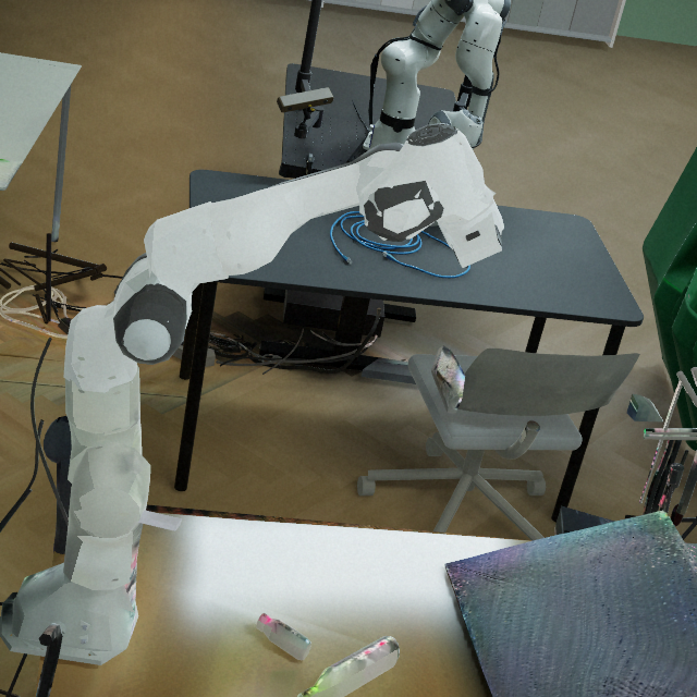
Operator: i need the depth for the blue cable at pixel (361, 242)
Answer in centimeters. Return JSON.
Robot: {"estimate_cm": 402}
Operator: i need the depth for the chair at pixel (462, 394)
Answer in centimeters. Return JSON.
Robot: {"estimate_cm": 356}
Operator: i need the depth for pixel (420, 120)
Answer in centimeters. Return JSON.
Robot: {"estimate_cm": 498}
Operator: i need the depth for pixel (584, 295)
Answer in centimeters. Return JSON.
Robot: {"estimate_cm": 400}
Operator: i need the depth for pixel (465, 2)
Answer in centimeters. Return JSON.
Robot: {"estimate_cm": 406}
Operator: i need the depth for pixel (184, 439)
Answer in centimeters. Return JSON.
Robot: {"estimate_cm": 399}
